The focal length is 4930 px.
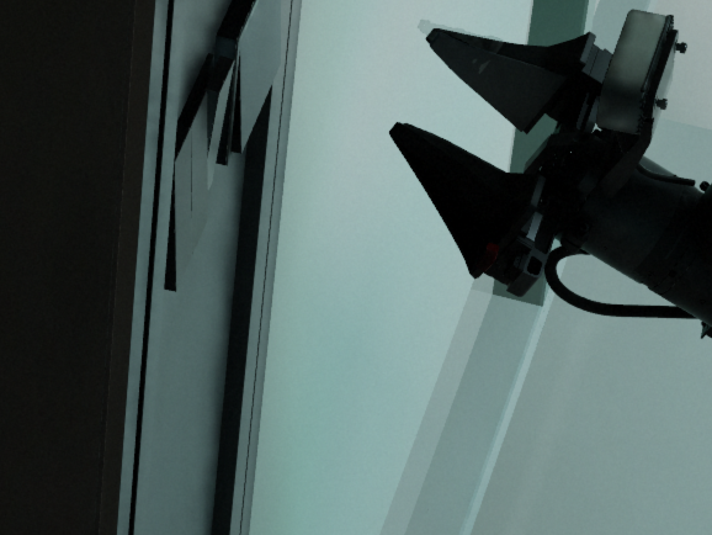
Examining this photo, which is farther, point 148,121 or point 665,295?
point 665,295

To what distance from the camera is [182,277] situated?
252.9 centimetres

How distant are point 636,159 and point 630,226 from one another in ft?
0.149

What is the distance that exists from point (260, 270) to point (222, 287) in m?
0.050

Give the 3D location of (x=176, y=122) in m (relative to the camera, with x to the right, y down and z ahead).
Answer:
(-0.085, -0.069, 2.343)

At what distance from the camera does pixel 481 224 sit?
8.167 feet

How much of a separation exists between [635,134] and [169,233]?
0.242 m

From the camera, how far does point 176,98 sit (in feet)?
7.635

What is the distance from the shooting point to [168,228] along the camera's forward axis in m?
2.389

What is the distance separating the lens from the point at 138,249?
2336mm

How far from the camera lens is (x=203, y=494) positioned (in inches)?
109.05

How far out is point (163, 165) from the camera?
2.335 metres

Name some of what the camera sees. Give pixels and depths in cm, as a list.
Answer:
- wide rocker (255, 74): 250.7 cm

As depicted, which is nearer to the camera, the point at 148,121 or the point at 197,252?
the point at 148,121

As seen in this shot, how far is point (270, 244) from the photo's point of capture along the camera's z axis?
8.914 ft

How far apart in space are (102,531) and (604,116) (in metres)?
0.326

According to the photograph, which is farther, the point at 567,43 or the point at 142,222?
the point at 567,43

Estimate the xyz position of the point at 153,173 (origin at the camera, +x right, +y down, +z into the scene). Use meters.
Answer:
(-0.096, -0.044, 2.326)
